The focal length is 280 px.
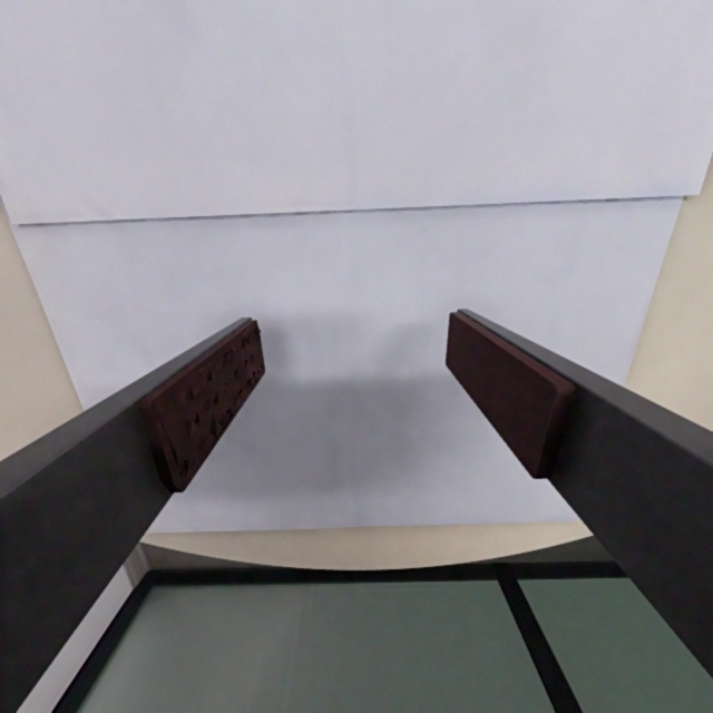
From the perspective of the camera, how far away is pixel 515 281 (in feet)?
0.434

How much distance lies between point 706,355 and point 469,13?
0.633ft

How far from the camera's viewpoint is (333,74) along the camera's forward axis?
0.105 metres

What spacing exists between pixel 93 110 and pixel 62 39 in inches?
0.83

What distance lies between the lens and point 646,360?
0.149 m

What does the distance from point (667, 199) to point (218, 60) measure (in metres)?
0.189

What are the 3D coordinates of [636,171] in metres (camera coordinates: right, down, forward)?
(0.114, -0.076, 0.116)

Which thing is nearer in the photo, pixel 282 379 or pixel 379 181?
pixel 379 181

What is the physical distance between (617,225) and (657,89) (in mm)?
47

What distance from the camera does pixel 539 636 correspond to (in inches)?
37.65

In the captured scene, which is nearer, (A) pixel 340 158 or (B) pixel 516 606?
(A) pixel 340 158

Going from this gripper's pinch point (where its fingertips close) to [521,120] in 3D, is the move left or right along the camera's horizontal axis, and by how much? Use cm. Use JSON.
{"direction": "right", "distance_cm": 6.4}

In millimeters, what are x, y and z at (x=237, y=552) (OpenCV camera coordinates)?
(-81, 134, 194)

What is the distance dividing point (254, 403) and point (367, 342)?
0.227 ft

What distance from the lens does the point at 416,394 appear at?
152 millimetres

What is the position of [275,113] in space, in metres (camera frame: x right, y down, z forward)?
(-0.031, -0.093, 0.109)

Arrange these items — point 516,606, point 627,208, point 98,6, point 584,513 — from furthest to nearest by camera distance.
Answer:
point 516,606
point 627,208
point 98,6
point 584,513

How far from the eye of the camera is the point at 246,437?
160 mm

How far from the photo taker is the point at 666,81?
0.106 m

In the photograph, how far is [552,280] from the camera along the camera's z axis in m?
0.132

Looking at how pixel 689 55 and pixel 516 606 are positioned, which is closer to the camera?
pixel 689 55

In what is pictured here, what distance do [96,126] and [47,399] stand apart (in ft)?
0.454

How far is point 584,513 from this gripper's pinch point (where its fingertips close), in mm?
71

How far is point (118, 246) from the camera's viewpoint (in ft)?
0.414

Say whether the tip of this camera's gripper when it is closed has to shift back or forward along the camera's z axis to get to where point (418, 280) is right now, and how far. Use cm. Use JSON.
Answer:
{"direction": "forward", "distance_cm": 3.4}

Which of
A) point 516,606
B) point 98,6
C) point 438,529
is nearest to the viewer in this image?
point 98,6

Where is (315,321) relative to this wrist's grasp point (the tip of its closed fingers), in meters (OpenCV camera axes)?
(-0.020, -0.012, 0.040)
